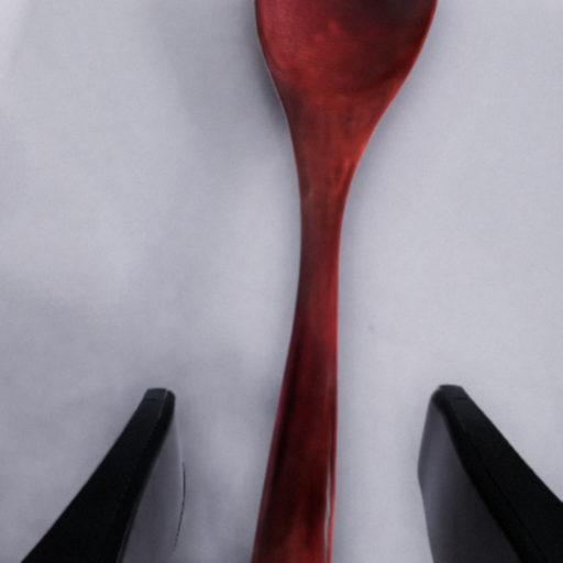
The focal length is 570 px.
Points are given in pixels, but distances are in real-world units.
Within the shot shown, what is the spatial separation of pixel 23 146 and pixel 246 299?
0.066 metres

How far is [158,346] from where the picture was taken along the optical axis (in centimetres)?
12.6

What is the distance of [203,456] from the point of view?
0.396 feet

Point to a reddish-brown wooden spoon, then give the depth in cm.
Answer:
(349, 83), 13.0 cm

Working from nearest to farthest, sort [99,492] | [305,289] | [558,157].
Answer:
[99,492], [305,289], [558,157]

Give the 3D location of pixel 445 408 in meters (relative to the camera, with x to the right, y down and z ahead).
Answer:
(0.026, 0.020, 0.091)

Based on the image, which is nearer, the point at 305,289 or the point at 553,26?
the point at 305,289

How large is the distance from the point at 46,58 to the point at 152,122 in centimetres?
3.2

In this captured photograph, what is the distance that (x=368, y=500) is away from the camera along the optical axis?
0.119 metres

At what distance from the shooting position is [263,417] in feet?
0.401

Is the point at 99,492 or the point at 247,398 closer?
the point at 99,492

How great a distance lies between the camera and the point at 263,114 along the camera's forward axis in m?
0.137

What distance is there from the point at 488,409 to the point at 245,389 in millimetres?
53

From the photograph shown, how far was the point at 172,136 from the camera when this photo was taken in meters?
0.136

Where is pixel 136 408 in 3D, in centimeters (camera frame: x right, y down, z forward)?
(-2.4, 2.1, 9.3)

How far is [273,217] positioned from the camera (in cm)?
13.2

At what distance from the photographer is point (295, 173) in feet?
0.440

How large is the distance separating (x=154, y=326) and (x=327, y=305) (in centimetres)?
4.1
